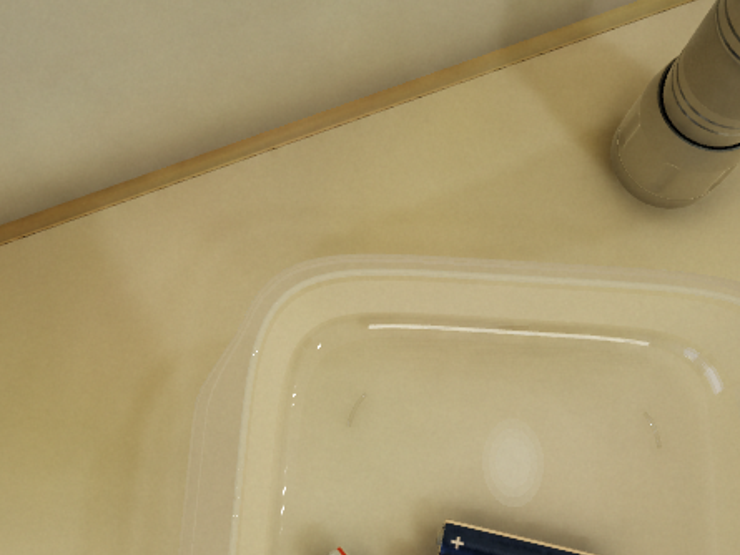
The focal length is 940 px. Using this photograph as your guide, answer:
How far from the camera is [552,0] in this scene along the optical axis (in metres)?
0.26

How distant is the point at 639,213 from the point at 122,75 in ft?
0.47

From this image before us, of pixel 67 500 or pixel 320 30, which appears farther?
pixel 67 500

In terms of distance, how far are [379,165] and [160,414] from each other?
0.09m

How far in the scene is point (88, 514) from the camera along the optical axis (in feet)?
0.82

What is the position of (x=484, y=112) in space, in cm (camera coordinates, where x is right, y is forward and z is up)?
(3.3, 27.3, 4.8)

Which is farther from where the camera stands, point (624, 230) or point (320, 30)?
point (624, 230)

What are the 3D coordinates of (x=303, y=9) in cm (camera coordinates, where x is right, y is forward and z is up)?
(-1.5, 21.4, 6.1)

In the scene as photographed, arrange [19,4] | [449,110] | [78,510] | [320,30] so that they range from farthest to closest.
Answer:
[449,110] → [78,510] → [320,30] → [19,4]

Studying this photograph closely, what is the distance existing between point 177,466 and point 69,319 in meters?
0.05

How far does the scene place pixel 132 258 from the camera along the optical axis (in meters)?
0.27

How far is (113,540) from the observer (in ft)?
0.82

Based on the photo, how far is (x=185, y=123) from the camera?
9.78 inches

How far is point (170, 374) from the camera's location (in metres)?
0.26

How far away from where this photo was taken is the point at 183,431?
0.26 m

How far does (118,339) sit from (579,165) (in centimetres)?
13.9

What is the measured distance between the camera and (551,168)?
0.27 metres
